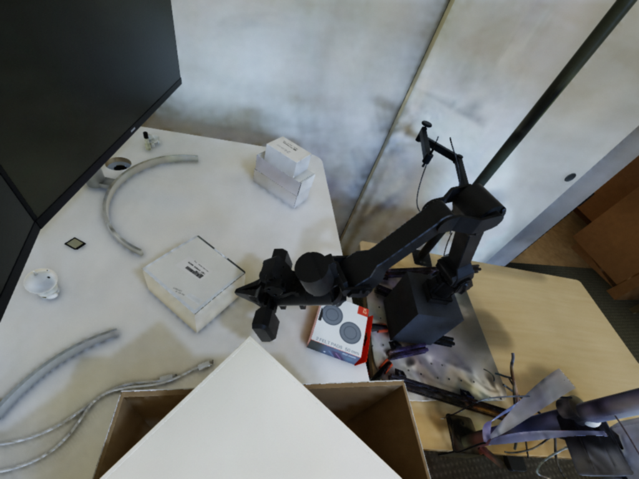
### Which is the more faraway one, the small white box located at column 280, row 193 or point column 340, row 222?
point column 340, row 222

### Out of point column 229, row 51 and point column 611, row 68, which is closer in?
point column 229, row 51

### Order point column 332, row 429 and point column 37, row 84 by distance to the camera: which is closest?
point column 332, row 429

### Check whether the distance from the camera to point column 412, row 95 exceeds 50 cm.
yes

